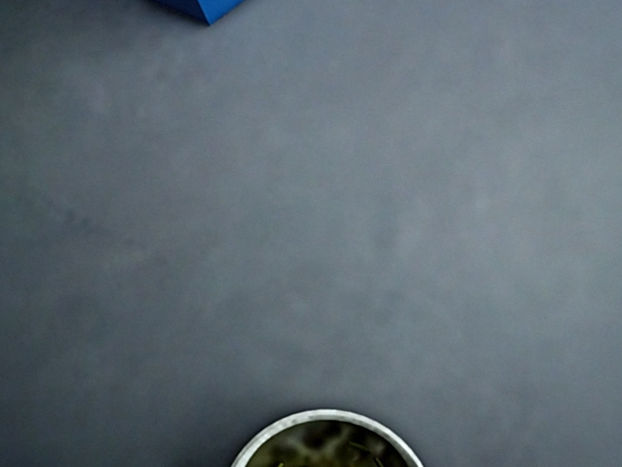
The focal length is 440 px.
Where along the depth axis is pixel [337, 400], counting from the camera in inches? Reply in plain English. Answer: From the lens, pixel [337, 400] is about 4.3 inches away.
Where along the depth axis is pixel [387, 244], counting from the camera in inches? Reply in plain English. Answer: From the lens, pixel [387, 244] is about 4.3 inches away.
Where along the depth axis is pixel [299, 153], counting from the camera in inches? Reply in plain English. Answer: From the lens, pixel [299, 153] is about 4.4 inches away.
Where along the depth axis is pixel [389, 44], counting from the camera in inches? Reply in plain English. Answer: From the lens, pixel [389, 44] is about 4.4 inches away.
